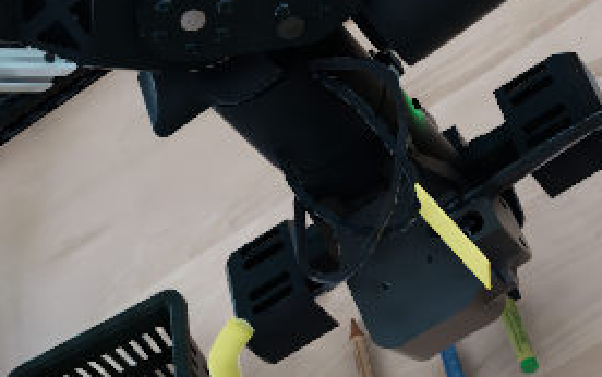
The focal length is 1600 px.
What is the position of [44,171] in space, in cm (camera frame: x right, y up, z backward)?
(-15.8, 1.1, -100.9)

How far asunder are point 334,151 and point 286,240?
9.3 cm

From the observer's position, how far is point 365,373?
759 millimetres

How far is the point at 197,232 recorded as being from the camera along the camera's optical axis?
0.90m

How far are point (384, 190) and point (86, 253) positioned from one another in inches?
14.37

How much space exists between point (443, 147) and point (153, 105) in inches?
4.85

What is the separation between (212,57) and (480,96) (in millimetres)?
307

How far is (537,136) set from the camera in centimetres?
63.4

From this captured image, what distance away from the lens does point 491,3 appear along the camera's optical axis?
1.885 feet

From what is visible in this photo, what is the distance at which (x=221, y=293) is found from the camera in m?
0.86

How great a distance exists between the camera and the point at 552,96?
2.097 ft

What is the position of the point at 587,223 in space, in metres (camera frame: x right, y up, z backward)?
(0.134, -0.016, -0.740)

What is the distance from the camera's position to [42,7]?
53.2 cm

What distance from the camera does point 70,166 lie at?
3.267 ft
